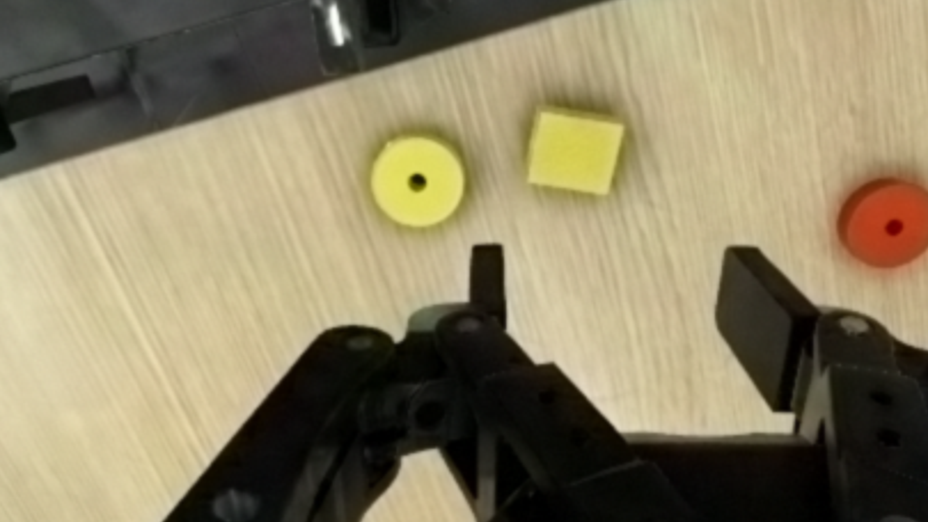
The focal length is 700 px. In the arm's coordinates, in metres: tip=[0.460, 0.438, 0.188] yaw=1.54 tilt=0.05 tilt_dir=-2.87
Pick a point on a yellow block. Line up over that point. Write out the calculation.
Yellow block: at (573, 161)
Spot straight below the gripper: (563, 172)
Error right in the picture ≈ 0.004 m
Error up in the picture ≈ 0.004 m
Picture right, in the arm's axes = (cos(yaw), sin(yaw)) = (cos(1.54), sin(1.54)) = (0.031, 1.000)
Picture up, in the arm's axes = (-sin(yaw), cos(yaw)) = (-1.000, 0.031)
Move = error right × picture right + error up × picture up = 0.004 × (0.031, 1.000) + 0.004 × (-1.000, 0.031) = (-0.004, 0.004) m
Goal = tip + move = (0.460, 0.438) + (-0.004, 0.004) = (0.456, 0.442) m
Distance to move = √((-0.004)² + 0.004²) = 0.006 m
Lined up already (within 0.02 m)? 0.006 < 0.02, so yes
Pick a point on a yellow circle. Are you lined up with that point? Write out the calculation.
Yellow circle: at (399, 163)
Spot straight below the gripper: (563, 172)
Error right in the picture ≈ -0.063 m
Error up in the picture ≈ 0.002 m
Picture right, in the arm's axes = (cos(yaw), sin(yaw)) = (cos(1.54), sin(1.54)) = (0.031, 1.000)
Picture up, in the arm's axes = (-sin(yaw), cos(yaw)) = (-1.000, 0.031)
Move = error right × picture right + error up × picture up = -0.063 × (0.031, 1.000) + 0.002 × (-1.000, 0.031) = (-0.004, -0.063) m
Goal = tip + move = (0.460, 0.438) + (-0.004, -0.063) = (0.456, 0.375) m
Distance to move = √((-0.004)² + (-0.063)²) = 0.063 m
Lined up (within 0.02 m)? 0.063 ≥ 0.02, so no
